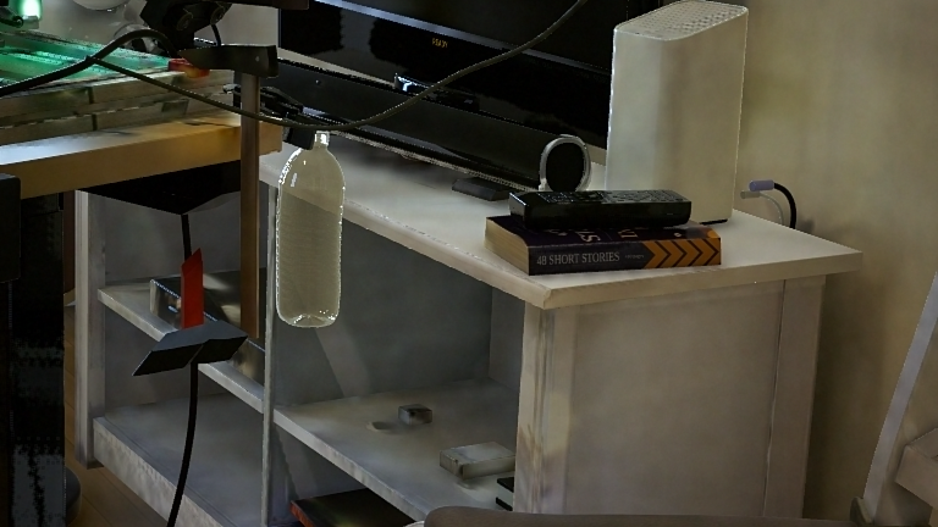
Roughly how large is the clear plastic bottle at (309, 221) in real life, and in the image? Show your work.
Physical span ~ 17.7 cm
Edge pixels: (304, 326), (313, 146)
Span in pixels = sqrt((313 - 304)**2 + (326 - 146)**2) = 180 px
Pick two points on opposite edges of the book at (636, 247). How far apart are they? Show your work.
Physical span ~ 21.6 cm
Edge pixels: (483, 244), (720, 250)
Span in pixels = sqrt((720 - 483)**2 + (250 - 244)**2) = 237 px
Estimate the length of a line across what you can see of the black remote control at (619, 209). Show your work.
Physical span ~ 16.6 cm
Edge pixels: (510, 211), (691, 208)
Span in pixels = sqrt((691 - 510)**2 + (211 - 208)**2) = 181 px
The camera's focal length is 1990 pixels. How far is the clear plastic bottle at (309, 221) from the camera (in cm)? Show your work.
Depth = focal length * physical span / span in pixels = 1990 * 17.7 / 180 = 195.7 cm
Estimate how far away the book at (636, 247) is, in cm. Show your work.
Depth = focal length * physical span / span in pixels = 1990 * 21.6 / 237 = 181.4 cm
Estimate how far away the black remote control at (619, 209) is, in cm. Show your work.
Depth = focal length * physical span / span in pixels = 1990 * 16.6 / 181 = 182.5 cm
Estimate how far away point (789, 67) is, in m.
2.015
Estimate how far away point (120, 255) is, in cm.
279.0
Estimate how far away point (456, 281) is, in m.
2.383
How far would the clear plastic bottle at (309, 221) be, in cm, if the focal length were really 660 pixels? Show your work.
Depth = focal length * physical span / span in pixels = 660 * 17.7 / 180 = 64.9 cm
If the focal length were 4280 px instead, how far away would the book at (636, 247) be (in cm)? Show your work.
Depth = focal length * physical span / span in pixels = 4280 * 21.6 / 237 = 390.1 cm
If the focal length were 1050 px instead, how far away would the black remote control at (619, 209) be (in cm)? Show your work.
Depth = focal length * physical span / span in pixels = 1050 * 16.6 / 181 = 96.3 cm
